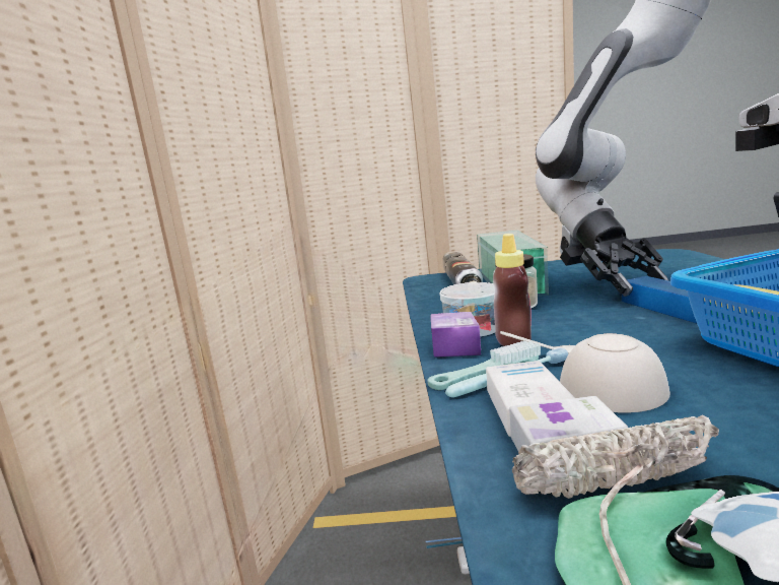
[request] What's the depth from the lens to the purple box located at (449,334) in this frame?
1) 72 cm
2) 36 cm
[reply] 1
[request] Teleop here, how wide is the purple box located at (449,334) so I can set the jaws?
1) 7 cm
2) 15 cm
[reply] 1
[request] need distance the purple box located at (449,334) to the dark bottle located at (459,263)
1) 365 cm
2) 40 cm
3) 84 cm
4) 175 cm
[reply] 2
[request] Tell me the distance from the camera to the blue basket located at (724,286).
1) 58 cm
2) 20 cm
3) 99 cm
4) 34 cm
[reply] 1
